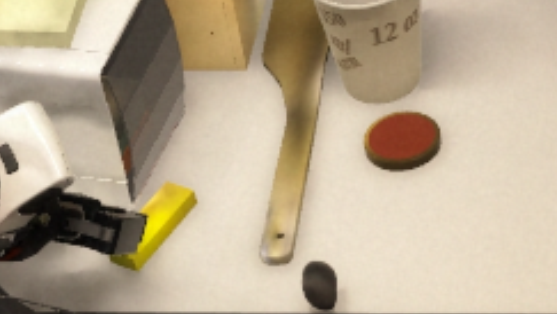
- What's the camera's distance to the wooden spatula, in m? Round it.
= 3.0
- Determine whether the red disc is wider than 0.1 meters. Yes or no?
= no
